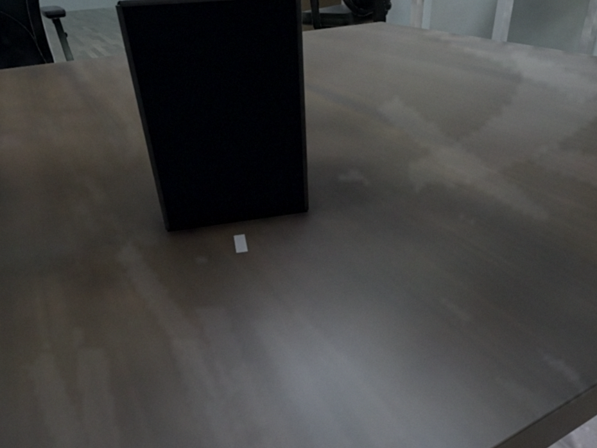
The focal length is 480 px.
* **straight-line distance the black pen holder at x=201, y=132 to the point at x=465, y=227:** 0.156 meters
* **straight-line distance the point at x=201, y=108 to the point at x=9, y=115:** 0.367 meters
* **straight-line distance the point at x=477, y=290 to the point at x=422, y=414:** 0.079 meters
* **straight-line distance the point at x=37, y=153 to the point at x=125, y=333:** 0.270 meters
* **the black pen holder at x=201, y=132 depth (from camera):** 0.257 meters
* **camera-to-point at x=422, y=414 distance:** 0.162 meters
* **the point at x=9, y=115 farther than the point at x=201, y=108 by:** 0.261 meters
